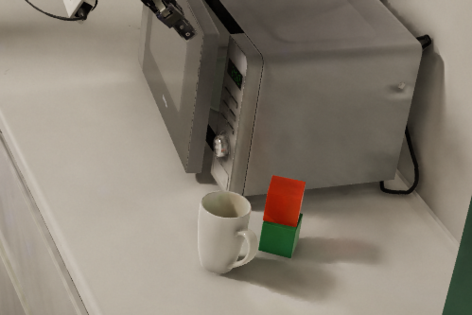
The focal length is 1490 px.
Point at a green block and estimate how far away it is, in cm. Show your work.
Position in the image: (277, 243)
Edge pixels: (262, 229), (298, 236)
Apparent size = √((298 − 262)² + (236 − 229)²) = 37 px
Actual size ≈ 5.6 cm
Depth = focal length × actual size ÷ apparent size = 1490 × 5.6 ÷ 37 = 225.5 cm
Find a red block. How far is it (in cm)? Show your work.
Position in the image: (275, 210)
Edge pixels: (279, 224), (288, 177)
Apparent size = √((288 − 279)² + (224 − 177)²) = 48 px
Actual size ≈ 6.8 cm
Depth = focal length × actual size ÷ apparent size = 1490 × 6.8 ÷ 48 = 211.1 cm
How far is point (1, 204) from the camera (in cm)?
243.9
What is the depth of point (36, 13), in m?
2.673
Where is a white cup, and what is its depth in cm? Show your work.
Position in the image: (229, 221)
Edge pixels: (227, 191), (227, 271)
Apparent size = 271 − 191 = 80 px
Actual size ≈ 11.3 cm
Depth = focal length × actual size ÷ apparent size = 1490 × 11.3 ÷ 80 = 210.5 cm
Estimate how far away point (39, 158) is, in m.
2.276
